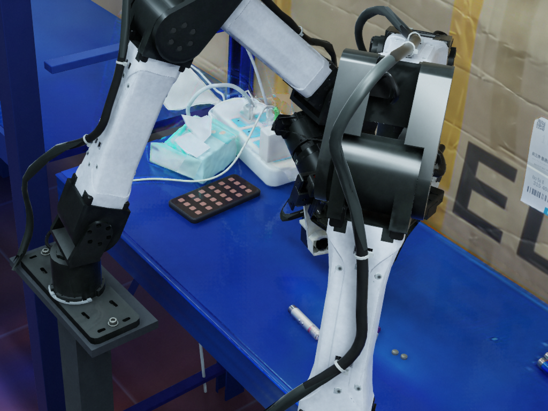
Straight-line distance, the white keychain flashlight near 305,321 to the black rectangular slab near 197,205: 0.30 m.
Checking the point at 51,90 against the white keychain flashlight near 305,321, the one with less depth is the white keychain flashlight near 305,321.
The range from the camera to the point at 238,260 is 1.24 m.
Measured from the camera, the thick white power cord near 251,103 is 1.55 m away.
